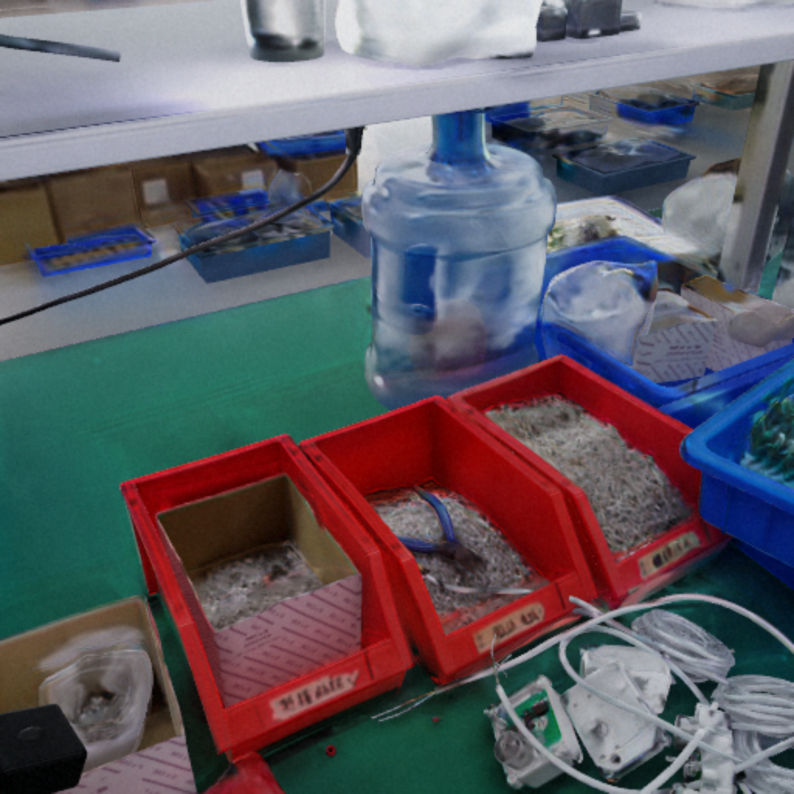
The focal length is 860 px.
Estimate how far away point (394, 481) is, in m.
0.872
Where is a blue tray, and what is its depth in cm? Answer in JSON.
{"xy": [628, 380], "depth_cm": 96.4}
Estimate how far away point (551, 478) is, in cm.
74.3
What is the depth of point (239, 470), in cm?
79.0
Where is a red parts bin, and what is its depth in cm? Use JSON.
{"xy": [239, 735], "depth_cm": 60.7}
